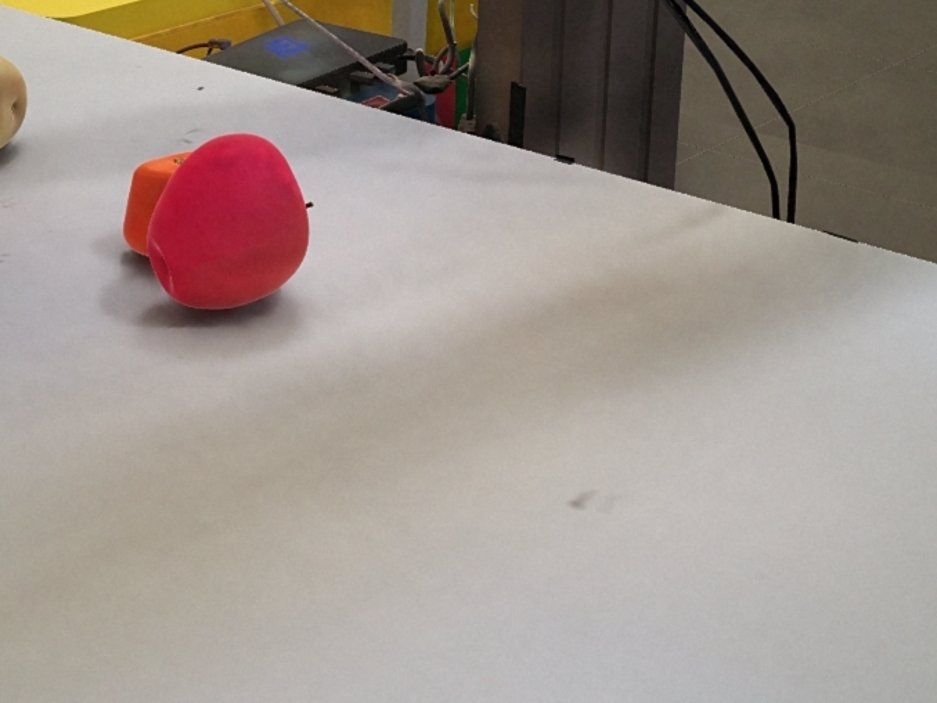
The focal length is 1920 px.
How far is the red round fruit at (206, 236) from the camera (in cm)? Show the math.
Physical size: about 8.4 cm
Endpoints: (153, 270), (297, 181)
Size in pixels = sqrt((297 - 153)^2 + (270 - 181)^2) = 169 px
Distance from the camera = focal length * physical size / size in pixels = 1920 * 8.4 / 169 = 95.4 cm
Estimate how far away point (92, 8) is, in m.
2.204
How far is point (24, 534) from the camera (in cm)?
74.0
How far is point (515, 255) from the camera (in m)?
1.009
